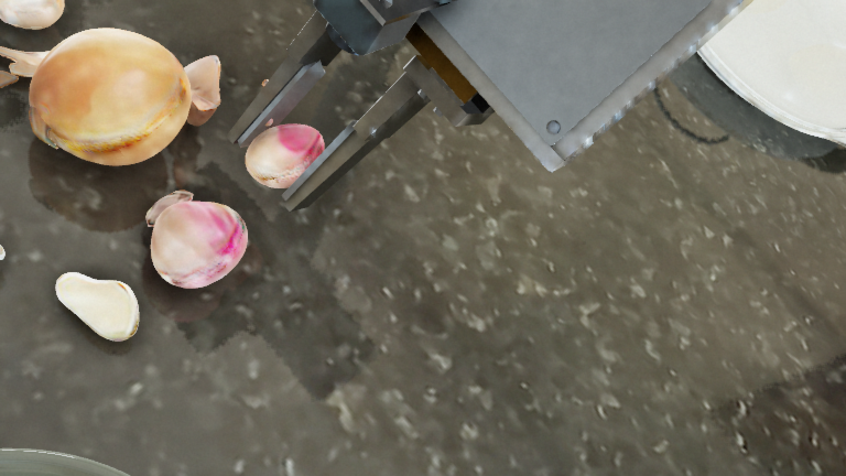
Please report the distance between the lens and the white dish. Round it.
approximately 52cm
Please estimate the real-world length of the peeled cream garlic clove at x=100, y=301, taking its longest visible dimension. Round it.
approximately 3cm
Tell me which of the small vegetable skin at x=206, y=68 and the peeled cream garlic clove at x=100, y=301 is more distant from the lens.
the small vegetable skin
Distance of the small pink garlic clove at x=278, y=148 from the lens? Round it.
approximately 29cm
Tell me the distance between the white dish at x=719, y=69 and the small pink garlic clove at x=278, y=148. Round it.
approximately 35cm
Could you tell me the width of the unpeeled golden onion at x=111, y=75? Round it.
approximately 6cm
